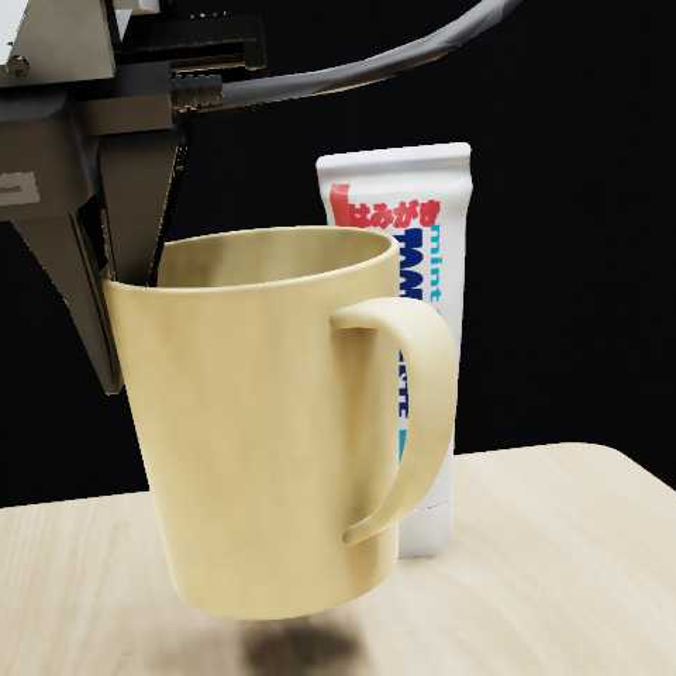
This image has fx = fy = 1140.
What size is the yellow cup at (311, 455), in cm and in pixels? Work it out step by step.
Physical size ≈ 12.5 cm
Edges: (257, 229), (346, 602)
Size in pixels = √((346 - 257)² + (602 - 229)²) = 383 px
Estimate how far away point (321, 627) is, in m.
0.39
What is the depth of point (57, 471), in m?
1.37
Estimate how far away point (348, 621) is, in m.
0.39
